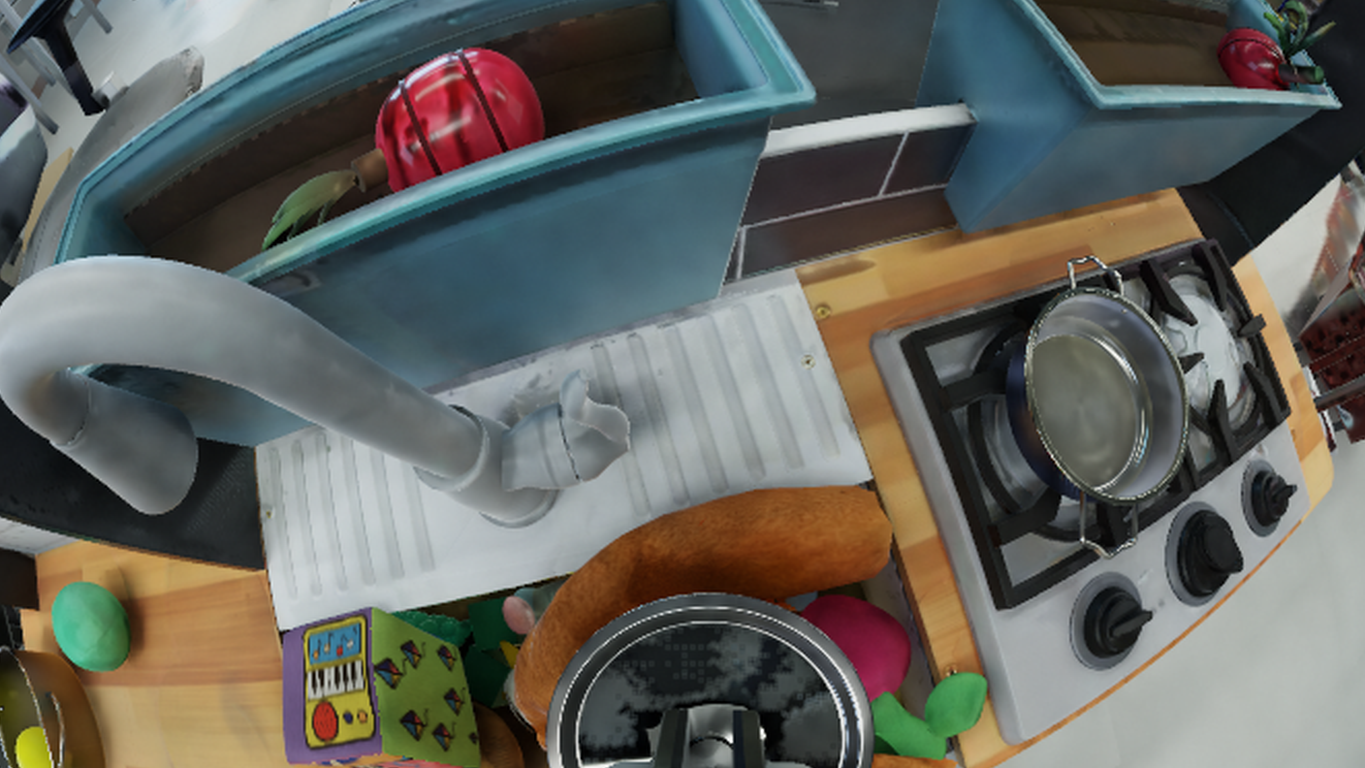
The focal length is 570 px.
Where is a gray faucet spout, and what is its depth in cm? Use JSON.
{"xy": [401, 426], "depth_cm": 13.1}
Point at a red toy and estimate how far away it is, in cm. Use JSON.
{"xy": [418, 114], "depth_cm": 12.1}
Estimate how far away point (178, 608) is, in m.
0.213
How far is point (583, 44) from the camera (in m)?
0.167
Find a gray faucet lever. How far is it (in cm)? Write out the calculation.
Pixel: (604, 430)
Endpoints: (530, 413), (588, 480)
Size in the image = sqrt((588 - 530)^2 + (480 - 413)^2) = 89 px
Real size: about 3.3 cm
Distance from the camera = focal length * real size / size in the image = 570 * 3.3 / 89 = 21.1 cm
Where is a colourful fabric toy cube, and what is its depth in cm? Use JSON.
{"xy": [370, 682], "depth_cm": 19.4}
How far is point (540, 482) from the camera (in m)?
0.199
